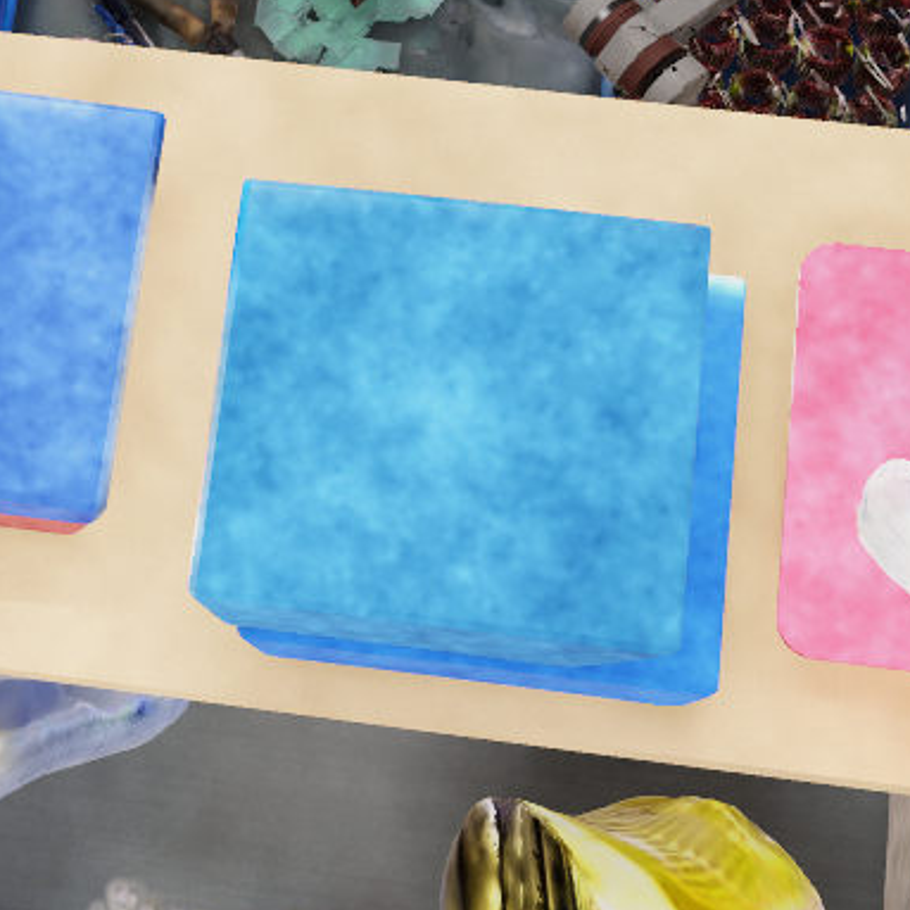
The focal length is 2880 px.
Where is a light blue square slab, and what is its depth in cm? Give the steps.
Position in the image: (397, 409)
Endpoints: (213, 399), (695, 452)
Size in the image = sqrt((695 - 213)^2 + (452 - 399)^2) = 485 px
True size: about 24.5 cm
Distance from the camera = focal length * true size / size in the image = 2880 * 24.5 / 485 = 145.5 cm
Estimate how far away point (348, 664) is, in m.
1.51
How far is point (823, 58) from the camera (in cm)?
222.2
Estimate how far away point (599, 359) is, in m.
1.47
